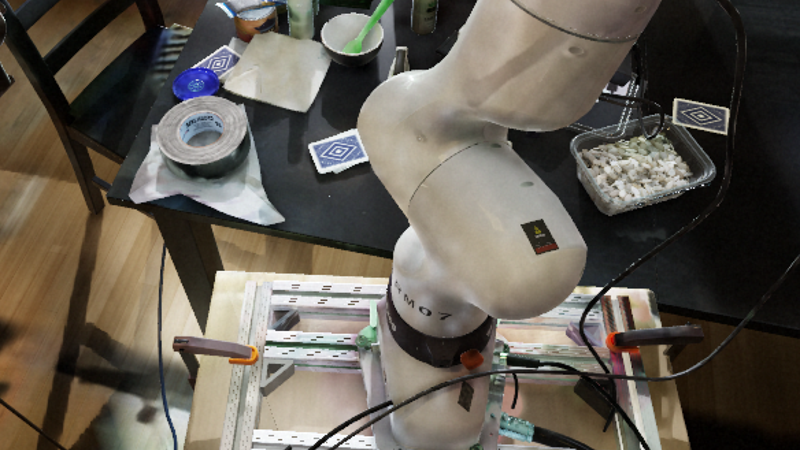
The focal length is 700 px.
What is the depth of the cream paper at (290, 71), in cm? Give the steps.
Physical span: about 16.4 cm
Endpoints: (239, 58), (322, 80)
Apparent span = sqrt((322 - 239)^2 + (80 - 58)^2) = 86 px
Depth = focal length * physical span / apparent span = 700 * 16.4 / 86 = 133.5 cm
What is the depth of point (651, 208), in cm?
109.3
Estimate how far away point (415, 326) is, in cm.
74.0
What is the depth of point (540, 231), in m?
0.527
